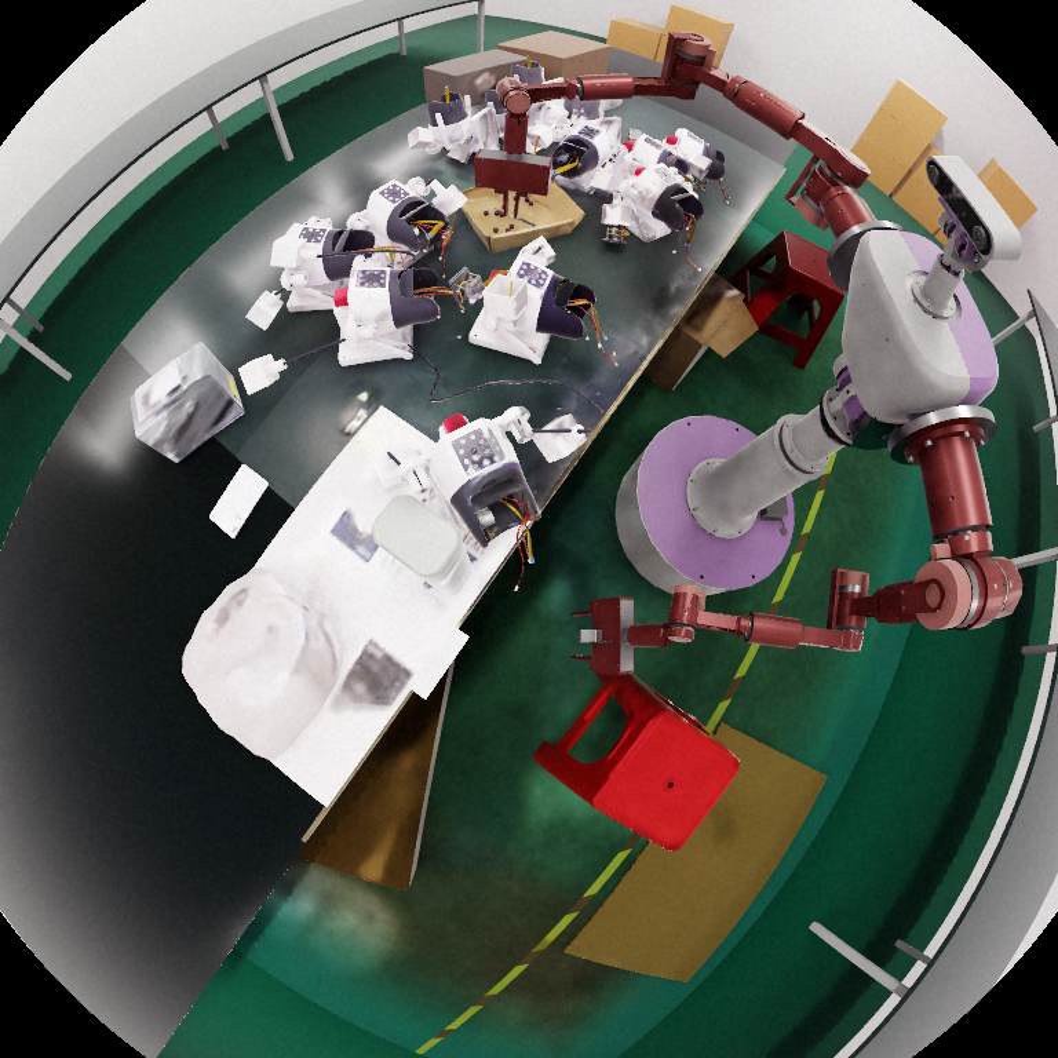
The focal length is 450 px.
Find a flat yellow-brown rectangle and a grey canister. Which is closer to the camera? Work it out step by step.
Flat yellow-brown rectangle: pixel (761, 762), depth ≈ 138.6 cm
Grey canister: pixel (422, 548), depth ≈ 48.9 cm
Depths: 48.9 < 138.6
Closer to the camera: grey canister
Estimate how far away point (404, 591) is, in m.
0.720
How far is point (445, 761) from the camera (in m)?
1.343
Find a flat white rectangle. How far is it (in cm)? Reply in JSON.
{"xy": [232, 522], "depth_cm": 71.8}
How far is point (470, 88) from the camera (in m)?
1.011
